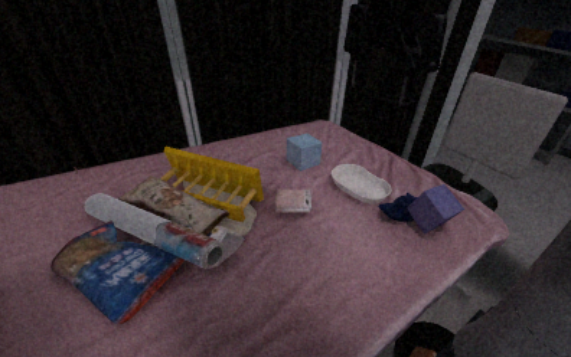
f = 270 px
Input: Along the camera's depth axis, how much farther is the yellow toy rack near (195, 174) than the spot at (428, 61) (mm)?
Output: 362 millimetres
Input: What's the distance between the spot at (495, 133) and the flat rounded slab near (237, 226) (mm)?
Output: 1163 millimetres
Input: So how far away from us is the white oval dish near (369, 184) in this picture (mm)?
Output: 694 millimetres
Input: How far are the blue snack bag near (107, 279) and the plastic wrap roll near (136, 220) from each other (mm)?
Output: 103 millimetres
